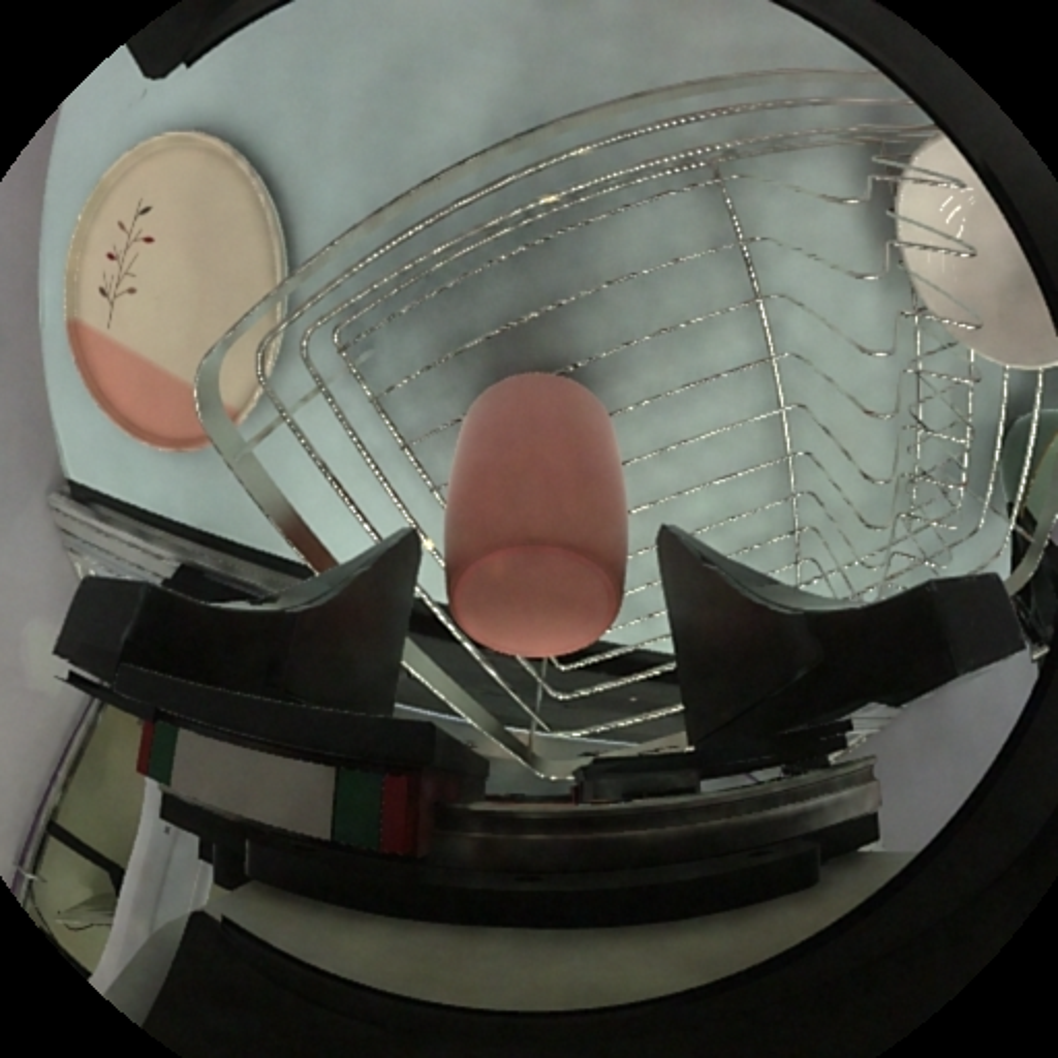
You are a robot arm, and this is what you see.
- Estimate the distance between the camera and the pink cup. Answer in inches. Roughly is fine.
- Approximately 5 inches.
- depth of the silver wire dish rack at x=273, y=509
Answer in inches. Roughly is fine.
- Approximately 5 inches.
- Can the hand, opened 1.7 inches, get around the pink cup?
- No.
